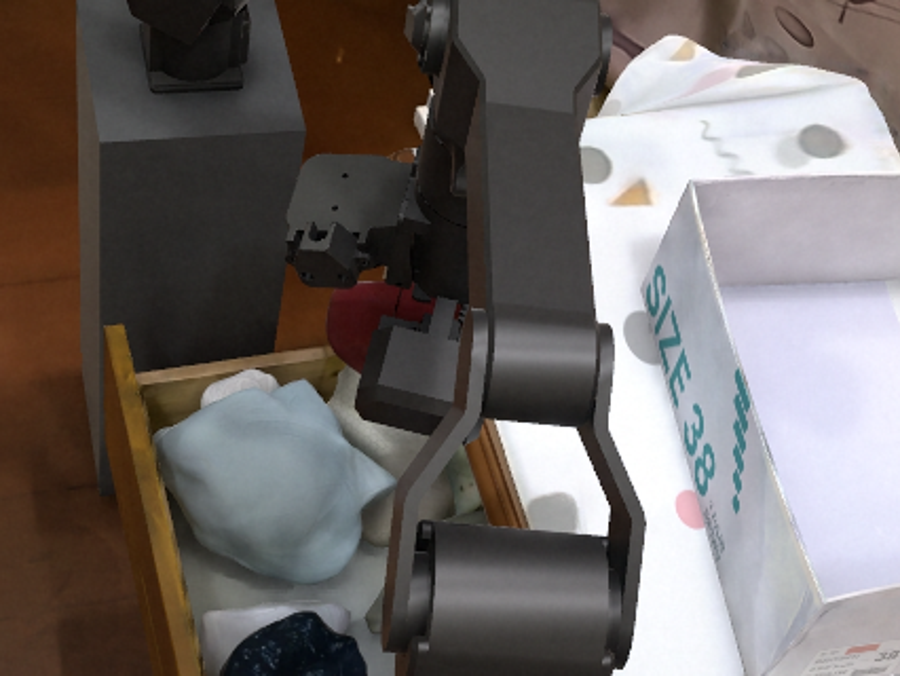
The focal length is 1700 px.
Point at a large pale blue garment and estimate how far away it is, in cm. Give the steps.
Position in the image: (282, 508)
Edges: (205, 407), (346, 565)
Size in pixels = √((346 - 205)² + (565 - 407)²) = 212 px
Actual size ≈ 15.4 cm
Depth = focal length × actual size / size in pixels = 1700 × 15.4 / 212 = 123.5 cm
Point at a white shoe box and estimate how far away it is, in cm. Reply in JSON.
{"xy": [825, 383], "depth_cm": 113.8}
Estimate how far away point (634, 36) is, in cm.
160.1
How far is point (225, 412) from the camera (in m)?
1.173
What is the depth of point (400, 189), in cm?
81.5
